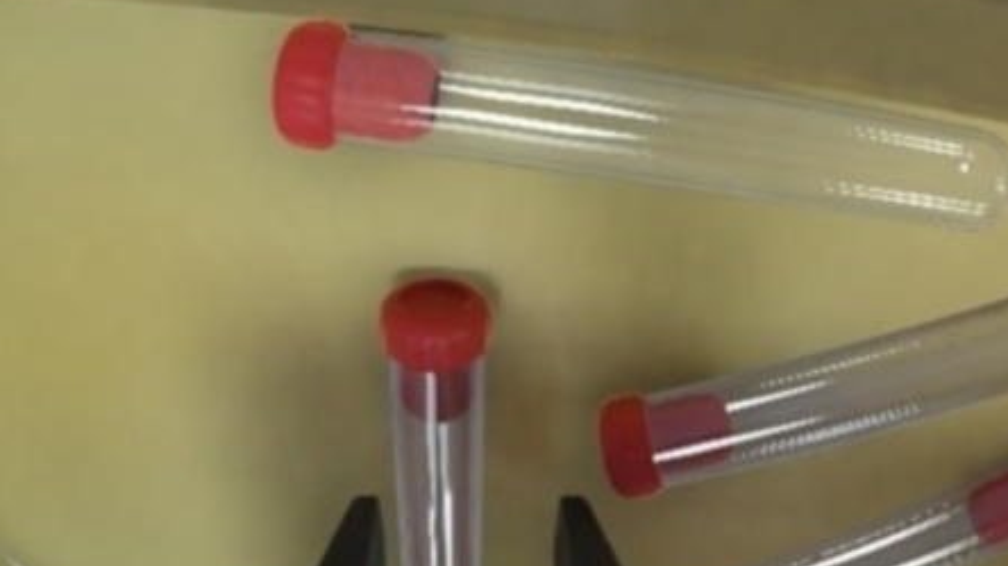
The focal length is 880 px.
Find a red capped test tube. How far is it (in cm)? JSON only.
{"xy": [430, 542], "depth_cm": 11.1}
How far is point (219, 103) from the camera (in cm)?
10.2
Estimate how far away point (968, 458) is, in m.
0.11
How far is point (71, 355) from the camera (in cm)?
12.3
